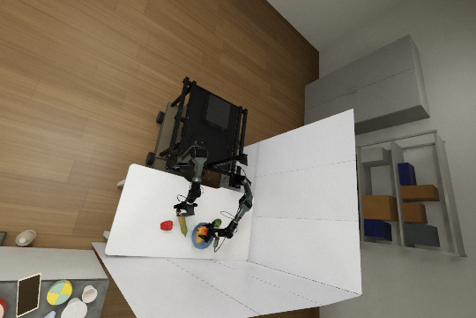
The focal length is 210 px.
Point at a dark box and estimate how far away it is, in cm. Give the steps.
Location: (216, 118)
Edges: (214, 127), (219, 99)
Size in the image = √((219 − 214)² + (127 − 99)²) = 28 px
Real size ≈ 27.3 cm
Depth = focal length × real size ÷ size in the image = 210 × 27.3 ÷ 28 = 204.8 cm
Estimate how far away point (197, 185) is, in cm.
127.9
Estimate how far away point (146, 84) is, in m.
2.436
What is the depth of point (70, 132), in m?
1.923
